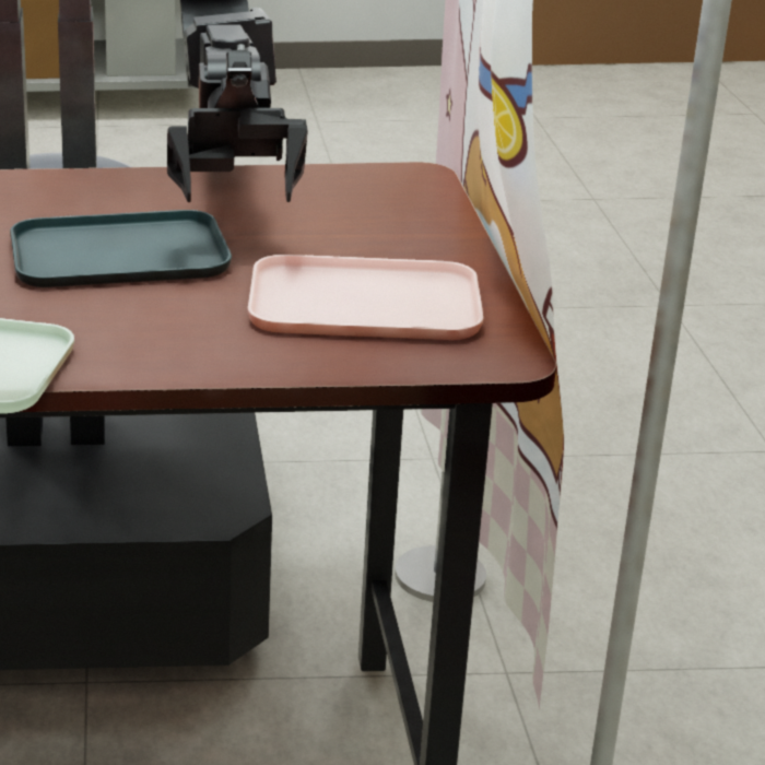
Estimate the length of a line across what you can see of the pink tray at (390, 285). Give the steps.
Physical span ≈ 23.8 cm
Edge pixels: (250, 292), (480, 302)
Apparent span = √((480 − 250)² + (302 − 292)²) = 230 px
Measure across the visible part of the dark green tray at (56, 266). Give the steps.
Physical span ≈ 23.8 cm
Edge pixels: (13, 254), (226, 241)
Apparent span = √((226 − 13)² + (254 − 241)²) = 213 px
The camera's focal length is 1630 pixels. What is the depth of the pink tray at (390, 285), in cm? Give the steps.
Distance from the camera = focal length × physical span / apparent span = 1630 × 23.8 / 230 = 168.7 cm
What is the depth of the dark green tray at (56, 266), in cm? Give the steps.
Distance from the camera = focal length × physical span / apparent span = 1630 × 23.8 / 213 = 182.1 cm
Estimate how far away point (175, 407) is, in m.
1.547
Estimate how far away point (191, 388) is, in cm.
153.9
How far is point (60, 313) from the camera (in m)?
1.689
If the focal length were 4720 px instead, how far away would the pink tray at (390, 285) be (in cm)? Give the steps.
Distance from the camera = focal length × physical span / apparent span = 4720 × 23.8 / 230 = 488.4 cm
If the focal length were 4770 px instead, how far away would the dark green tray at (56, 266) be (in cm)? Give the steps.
Distance from the camera = focal length × physical span / apparent span = 4770 × 23.8 / 213 = 533.0 cm
